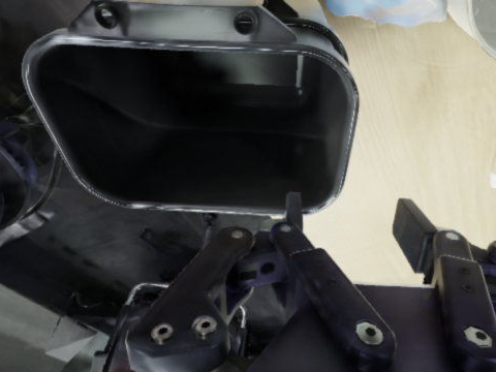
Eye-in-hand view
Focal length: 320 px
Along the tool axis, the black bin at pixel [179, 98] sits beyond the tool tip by 20.0 centimetres.
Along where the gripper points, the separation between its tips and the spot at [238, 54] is 19.2 centimetres.
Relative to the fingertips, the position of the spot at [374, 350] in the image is lower.
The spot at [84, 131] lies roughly 19.2 centimetres from the fingertips.
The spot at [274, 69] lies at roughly 33.2 centimetres from the camera.
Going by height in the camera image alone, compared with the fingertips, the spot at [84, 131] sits higher.
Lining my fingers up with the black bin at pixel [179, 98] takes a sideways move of 15.4 centimetres left.
